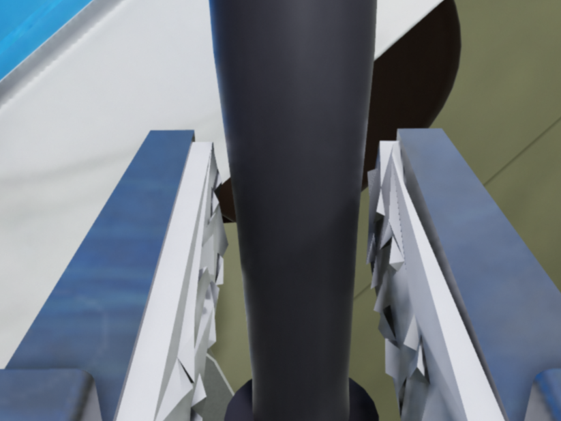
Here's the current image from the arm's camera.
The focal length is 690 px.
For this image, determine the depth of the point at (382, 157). ~66 millimeters
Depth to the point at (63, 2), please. ~147 millimeters
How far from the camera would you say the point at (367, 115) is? ~60 millimeters
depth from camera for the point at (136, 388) ~38 millimeters
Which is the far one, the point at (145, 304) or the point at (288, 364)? the point at (288, 364)
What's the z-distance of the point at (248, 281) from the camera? ~68 millimeters
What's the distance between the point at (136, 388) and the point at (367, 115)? ~33 millimeters
